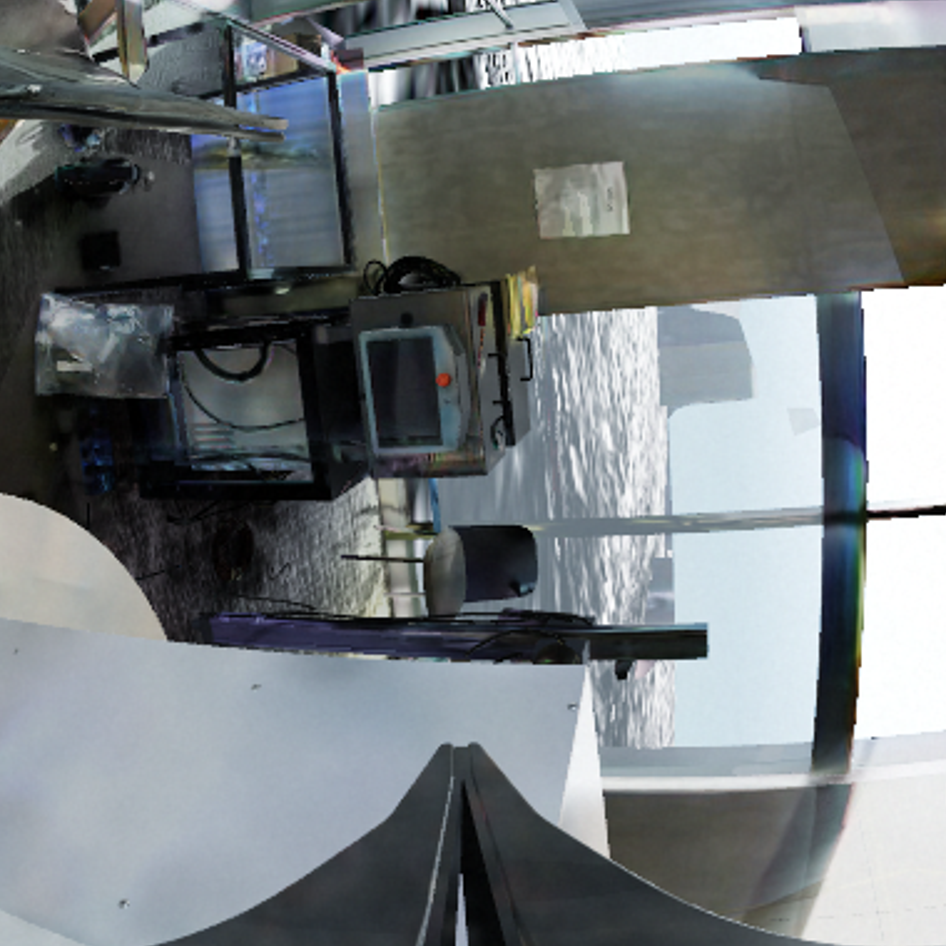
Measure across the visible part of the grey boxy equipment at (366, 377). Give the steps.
True size ≈ 115.5 cm
Endpoints: (129, 419), (532, 349)
Size in pixels = √((532 - 129)² + (419 - 349)²) = 409 px
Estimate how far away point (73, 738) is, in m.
0.510
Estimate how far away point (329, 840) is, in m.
0.410
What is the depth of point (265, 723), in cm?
50.9
